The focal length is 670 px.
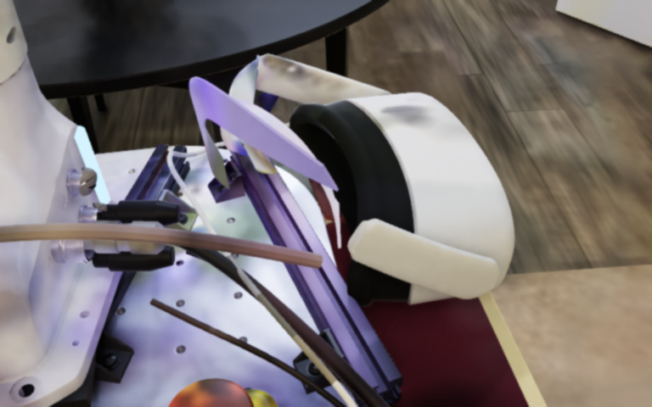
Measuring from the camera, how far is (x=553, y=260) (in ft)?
5.092

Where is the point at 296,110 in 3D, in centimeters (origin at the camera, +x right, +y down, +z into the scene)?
(-2.4, -7.5, 54.2)

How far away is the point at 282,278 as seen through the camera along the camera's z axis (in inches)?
19.10

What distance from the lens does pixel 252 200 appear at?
1.776ft

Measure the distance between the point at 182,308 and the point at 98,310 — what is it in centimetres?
6.3

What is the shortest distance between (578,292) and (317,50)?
1.252 m

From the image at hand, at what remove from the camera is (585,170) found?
5.943 ft

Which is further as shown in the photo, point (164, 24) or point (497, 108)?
point (497, 108)

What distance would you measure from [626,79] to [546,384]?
1289 millimetres

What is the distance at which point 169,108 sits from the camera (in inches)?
80.06

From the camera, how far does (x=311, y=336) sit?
1.255ft

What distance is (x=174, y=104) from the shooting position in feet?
6.720

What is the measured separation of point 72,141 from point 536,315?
1.194 meters

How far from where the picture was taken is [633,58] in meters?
2.287

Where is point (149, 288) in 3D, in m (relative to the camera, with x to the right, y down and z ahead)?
(-0.125, 0.061, 0.479)

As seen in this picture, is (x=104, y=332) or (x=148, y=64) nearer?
(x=104, y=332)

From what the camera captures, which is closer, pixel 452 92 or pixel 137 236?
pixel 137 236

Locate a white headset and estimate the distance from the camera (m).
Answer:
(406, 243), 0.399 m
